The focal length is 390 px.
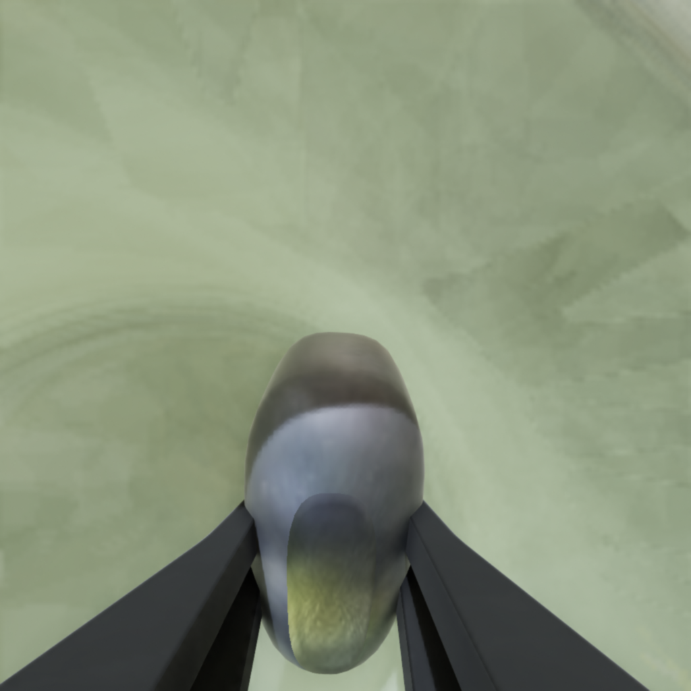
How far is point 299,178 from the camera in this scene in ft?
0.23

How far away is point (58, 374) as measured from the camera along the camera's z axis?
0.14m

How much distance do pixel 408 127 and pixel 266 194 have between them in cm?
3.3

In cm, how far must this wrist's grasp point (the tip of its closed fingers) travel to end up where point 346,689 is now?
9.9

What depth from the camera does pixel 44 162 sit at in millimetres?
64

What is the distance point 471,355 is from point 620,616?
7.3cm

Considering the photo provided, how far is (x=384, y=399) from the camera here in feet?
0.25

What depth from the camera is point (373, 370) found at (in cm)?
8.2

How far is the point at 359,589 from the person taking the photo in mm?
81

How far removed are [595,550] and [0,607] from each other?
0.18 metres

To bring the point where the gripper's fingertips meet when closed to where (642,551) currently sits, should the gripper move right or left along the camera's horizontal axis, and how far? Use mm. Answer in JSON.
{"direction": "right", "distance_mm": 71}

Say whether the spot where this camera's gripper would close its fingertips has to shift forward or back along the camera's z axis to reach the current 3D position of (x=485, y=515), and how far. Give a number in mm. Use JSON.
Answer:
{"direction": "forward", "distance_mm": 33}

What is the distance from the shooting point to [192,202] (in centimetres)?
8.1

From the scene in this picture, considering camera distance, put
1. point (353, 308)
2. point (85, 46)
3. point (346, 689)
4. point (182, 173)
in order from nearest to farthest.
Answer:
point (85, 46), point (182, 173), point (353, 308), point (346, 689)

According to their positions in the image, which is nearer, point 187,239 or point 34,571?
point 187,239

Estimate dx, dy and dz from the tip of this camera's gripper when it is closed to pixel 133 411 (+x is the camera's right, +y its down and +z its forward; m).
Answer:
(-0.073, -0.018, 0.031)

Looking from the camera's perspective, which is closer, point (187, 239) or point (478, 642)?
point (478, 642)

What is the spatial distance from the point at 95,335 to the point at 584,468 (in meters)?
0.16

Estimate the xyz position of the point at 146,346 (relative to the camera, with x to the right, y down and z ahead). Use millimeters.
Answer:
(-74, 0, 144)

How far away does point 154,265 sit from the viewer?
11.7cm

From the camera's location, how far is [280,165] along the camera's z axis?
0.219ft

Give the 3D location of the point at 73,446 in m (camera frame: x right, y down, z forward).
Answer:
(-0.093, 0.035, 0.134)

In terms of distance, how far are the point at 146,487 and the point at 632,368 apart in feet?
0.48

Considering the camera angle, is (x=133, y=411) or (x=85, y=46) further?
(x=133, y=411)

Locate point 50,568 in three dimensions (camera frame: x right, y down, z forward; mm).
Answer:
(-96, 73, 127)

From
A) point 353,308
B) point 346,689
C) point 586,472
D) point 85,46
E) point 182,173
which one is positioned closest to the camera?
point 85,46

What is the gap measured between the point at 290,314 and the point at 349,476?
3.58 inches
